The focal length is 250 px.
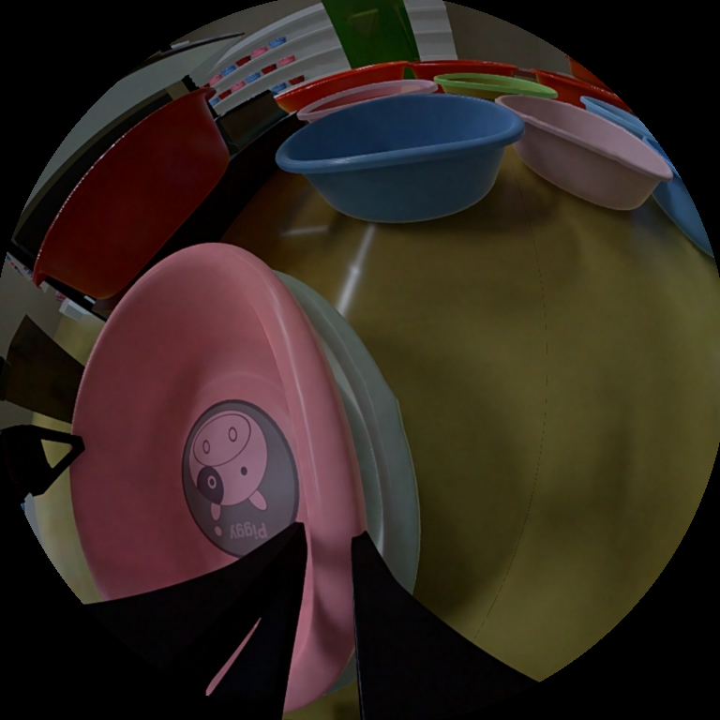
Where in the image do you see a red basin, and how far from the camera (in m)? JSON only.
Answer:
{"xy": [133, 182], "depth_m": 0.169}

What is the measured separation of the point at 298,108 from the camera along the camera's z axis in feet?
1.919

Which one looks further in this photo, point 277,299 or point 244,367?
point 244,367

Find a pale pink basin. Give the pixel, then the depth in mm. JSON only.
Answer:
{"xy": [547, 141], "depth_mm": 194}

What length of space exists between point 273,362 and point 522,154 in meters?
0.499

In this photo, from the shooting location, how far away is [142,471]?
199 millimetres

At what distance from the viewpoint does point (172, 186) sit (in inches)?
8.70

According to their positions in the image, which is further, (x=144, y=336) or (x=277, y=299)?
(x=144, y=336)

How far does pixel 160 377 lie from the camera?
8.66 inches

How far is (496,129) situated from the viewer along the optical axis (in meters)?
0.228

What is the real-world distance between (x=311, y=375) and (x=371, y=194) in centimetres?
25.4

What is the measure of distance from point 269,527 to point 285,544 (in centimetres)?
16.9

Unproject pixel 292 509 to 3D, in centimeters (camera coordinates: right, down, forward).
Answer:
(-5.3, 11.8, 17.3)

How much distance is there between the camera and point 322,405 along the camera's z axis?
6.7 centimetres

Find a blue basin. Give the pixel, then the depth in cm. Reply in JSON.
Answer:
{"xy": [410, 140], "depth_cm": 36.2}

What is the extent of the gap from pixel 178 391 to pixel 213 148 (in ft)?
1.226

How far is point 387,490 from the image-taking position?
86 mm

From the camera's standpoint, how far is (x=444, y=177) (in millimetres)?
206

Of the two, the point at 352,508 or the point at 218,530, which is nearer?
the point at 352,508

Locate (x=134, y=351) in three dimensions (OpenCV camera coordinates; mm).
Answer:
(-228, -9, 186)
